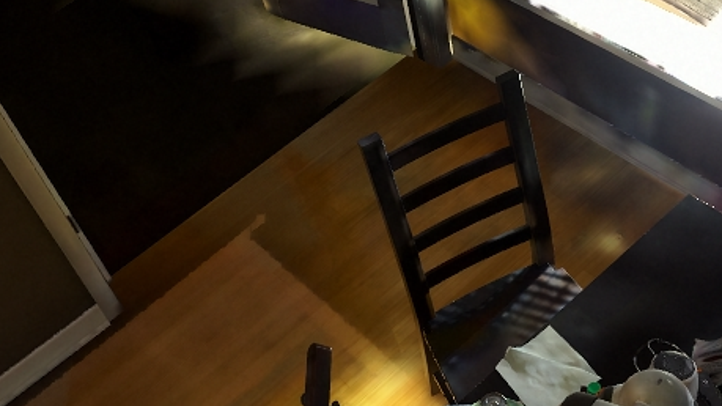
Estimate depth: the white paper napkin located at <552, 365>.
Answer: Approximately 2.16 meters.
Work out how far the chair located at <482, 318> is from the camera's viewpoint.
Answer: Approximately 2.63 meters.
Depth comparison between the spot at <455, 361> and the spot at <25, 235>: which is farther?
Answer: The spot at <25, 235>.
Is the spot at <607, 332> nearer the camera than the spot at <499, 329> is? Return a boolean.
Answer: True
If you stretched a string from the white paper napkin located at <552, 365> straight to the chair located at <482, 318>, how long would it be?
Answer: Approximately 0.47 meters.
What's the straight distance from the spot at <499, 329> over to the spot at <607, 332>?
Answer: Approximately 0.44 meters.
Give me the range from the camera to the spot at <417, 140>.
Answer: Approximately 2.36 meters.
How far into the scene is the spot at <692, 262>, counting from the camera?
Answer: Approximately 2.28 meters.
